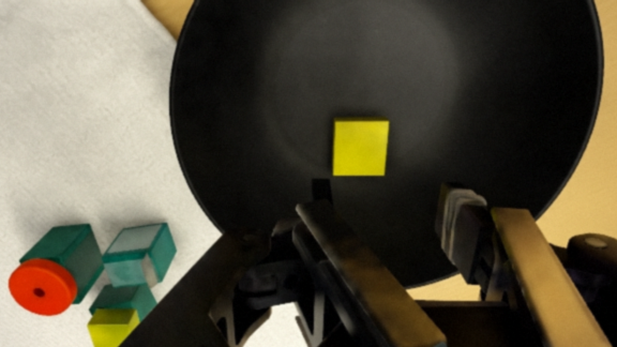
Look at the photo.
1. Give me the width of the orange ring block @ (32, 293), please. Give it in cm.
3.6
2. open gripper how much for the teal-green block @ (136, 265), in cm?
4.4
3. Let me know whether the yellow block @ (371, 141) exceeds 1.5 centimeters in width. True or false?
true
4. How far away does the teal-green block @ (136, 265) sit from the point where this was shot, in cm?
24.8
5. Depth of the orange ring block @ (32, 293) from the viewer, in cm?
24.4
